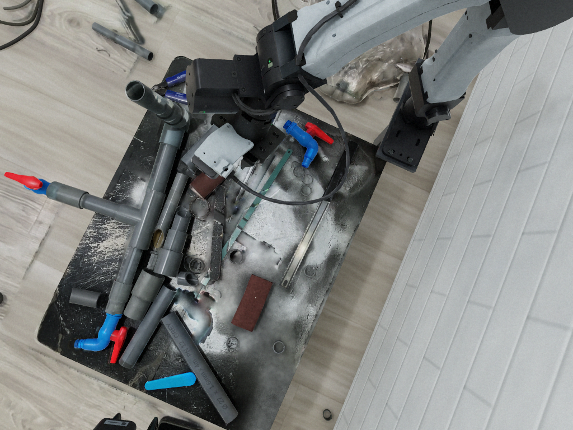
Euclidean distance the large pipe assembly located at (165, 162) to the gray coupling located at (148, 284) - 22cm.
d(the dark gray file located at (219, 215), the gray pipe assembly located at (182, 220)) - 7cm.
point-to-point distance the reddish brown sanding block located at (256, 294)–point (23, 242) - 67cm.
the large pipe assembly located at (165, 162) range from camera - 67cm.
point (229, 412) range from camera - 64cm.
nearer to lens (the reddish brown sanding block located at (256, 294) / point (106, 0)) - The reddish brown sanding block located at (256, 294).
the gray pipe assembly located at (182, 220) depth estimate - 67cm.
